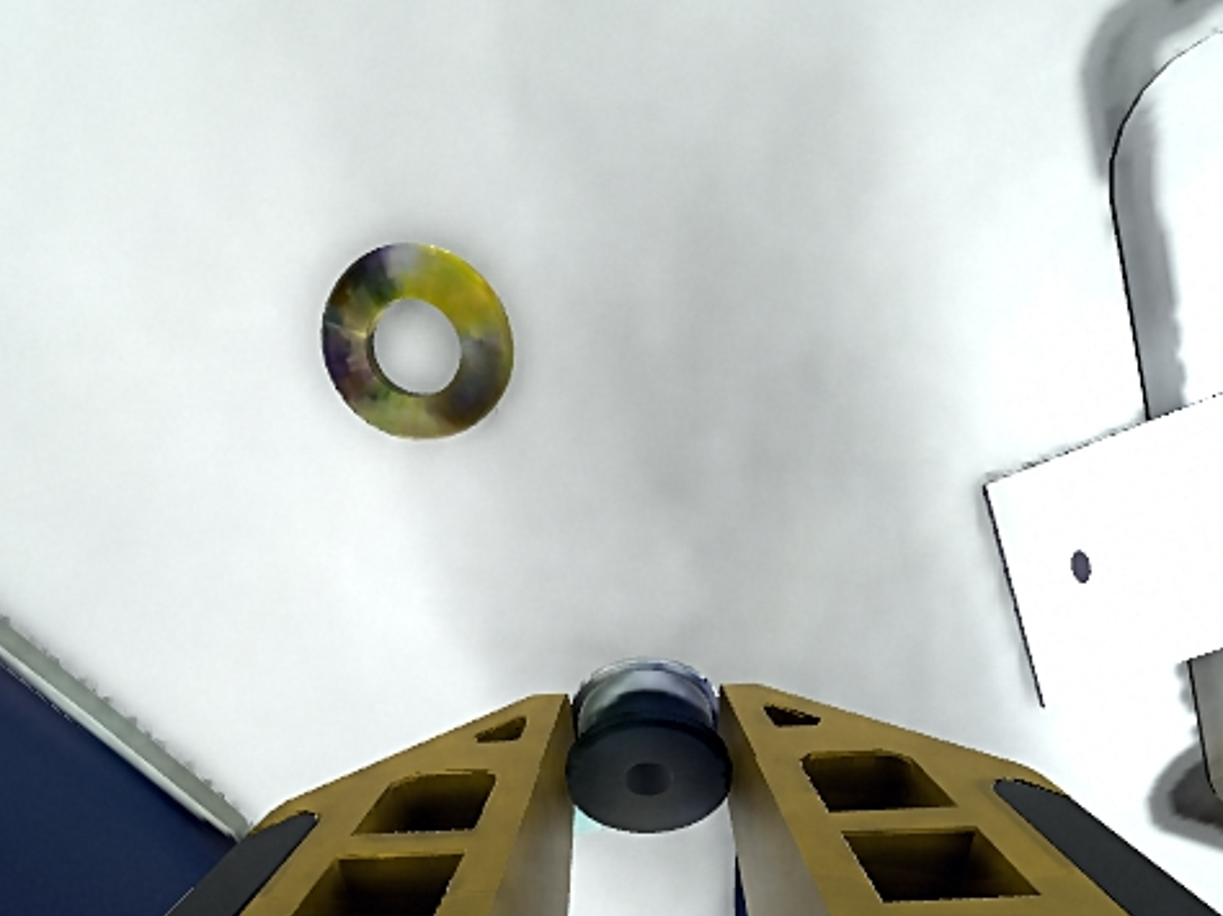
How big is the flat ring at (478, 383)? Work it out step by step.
Actual size: about 3.6 cm
Edge pixels: (371, 252), (461, 432)
Size in the image = sqrt((461 - 371)^2 + (432 - 252)^2) = 201 px
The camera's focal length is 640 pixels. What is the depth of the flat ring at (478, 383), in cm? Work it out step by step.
Distance = focal length * actual size / size in the image = 640 * 3.6 / 201 = 11.5 cm
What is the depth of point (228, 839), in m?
0.160
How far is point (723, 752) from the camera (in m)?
0.081
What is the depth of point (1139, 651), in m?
0.145
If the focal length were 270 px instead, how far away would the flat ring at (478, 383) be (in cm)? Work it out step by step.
Distance = focal length * actual size / size in the image = 270 * 3.6 / 201 = 4.8 cm
